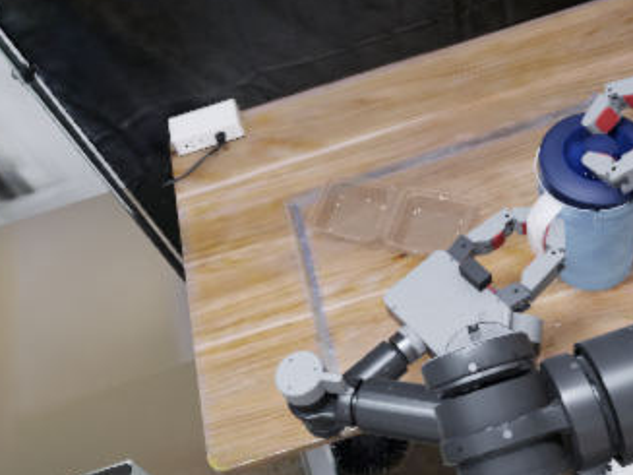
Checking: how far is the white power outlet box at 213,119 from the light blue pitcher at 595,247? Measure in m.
Approximately 0.81 m.

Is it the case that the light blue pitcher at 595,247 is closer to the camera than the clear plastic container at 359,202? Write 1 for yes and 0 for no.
1

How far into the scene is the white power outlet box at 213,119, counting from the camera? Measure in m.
Approximately 1.61 m.

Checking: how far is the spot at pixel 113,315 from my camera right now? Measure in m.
Approximately 2.55 m.

